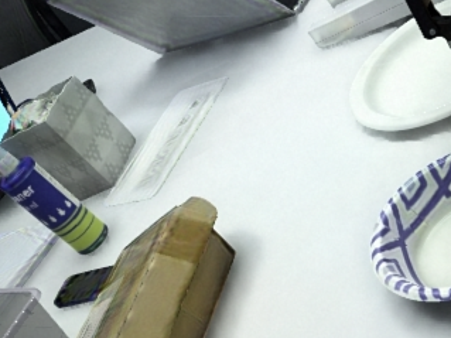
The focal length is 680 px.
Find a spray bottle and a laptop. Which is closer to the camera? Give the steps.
Spray bottle: at (40, 190), depth ≈ 81.5 cm
Laptop: at (174, 6), depth ≈ 104.6 cm
Compare the depths: 81.5 < 104.6
Closer: spray bottle
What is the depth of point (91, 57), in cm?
153.6
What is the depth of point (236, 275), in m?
0.673
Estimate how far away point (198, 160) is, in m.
0.889
